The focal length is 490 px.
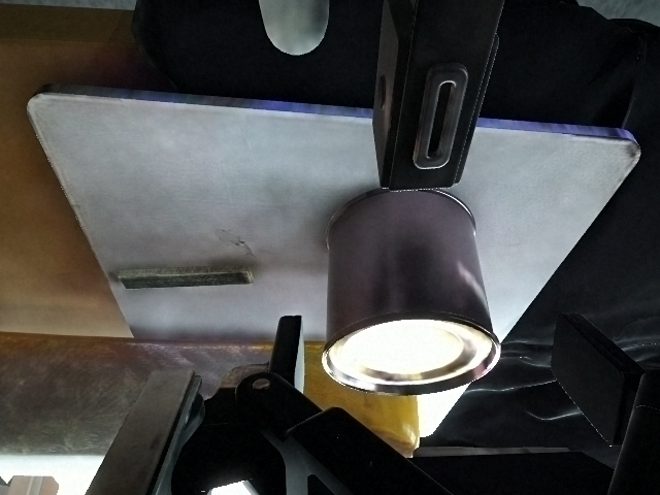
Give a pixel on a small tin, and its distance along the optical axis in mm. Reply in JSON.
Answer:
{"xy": [423, 270], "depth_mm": 152}

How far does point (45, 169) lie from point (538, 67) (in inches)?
7.41

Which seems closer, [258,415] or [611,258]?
[258,415]

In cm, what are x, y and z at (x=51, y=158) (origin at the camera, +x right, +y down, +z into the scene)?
(-9.5, -3.0, 16.6)

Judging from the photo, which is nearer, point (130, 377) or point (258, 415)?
point (258, 415)

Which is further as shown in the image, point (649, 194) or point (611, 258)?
point (611, 258)

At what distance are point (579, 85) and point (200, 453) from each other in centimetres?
16.2

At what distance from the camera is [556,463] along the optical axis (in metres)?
0.09

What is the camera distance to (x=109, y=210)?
7.34 inches

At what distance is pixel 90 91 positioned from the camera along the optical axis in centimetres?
14.8

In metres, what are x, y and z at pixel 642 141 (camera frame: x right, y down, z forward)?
(0.118, -0.040, 0.185)

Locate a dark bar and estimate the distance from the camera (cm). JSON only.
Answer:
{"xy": [223, 276], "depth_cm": 21.3}

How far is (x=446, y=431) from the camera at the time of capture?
38.4 cm

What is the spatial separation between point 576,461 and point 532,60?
0.12m

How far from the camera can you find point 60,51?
0.16 m

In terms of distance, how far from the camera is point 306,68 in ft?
0.49

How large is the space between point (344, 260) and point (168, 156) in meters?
0.07

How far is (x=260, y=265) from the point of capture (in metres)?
0.21

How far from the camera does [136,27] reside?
14.0cm
